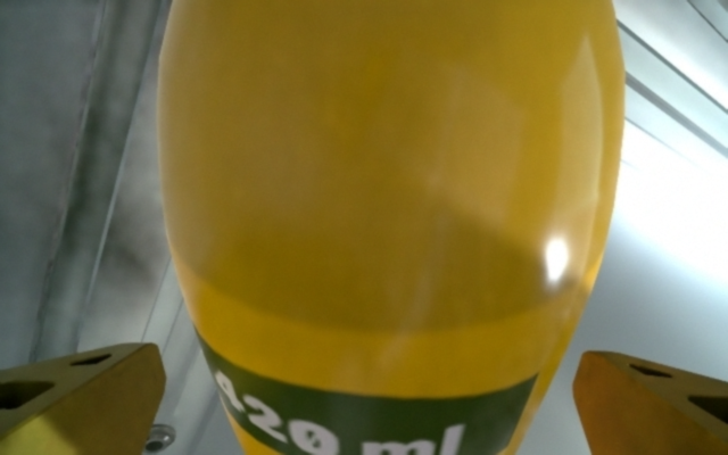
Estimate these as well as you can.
For point (138, 54), give the up-or-down offset from the gripper's boresight in the wrist image. 6.4 cm up
lateral offset of point (75, 275) from the gripper fingers? 7.5 cm to the left
how far ahead along the gripper direction is point (75, 275) roughly 1.9 cm
what in-plane offset gets the end effector aligned with point (26, 216) in the wrist cam view 7.1 cm to the left / 3.3 cm up
What's the left-right separation from the fingertips to point (138, 54)? 4.7 cm to the left
Would the gripper still be short of point (26, 216) after advancing 2 cm in the direction it points? (yes/no) no
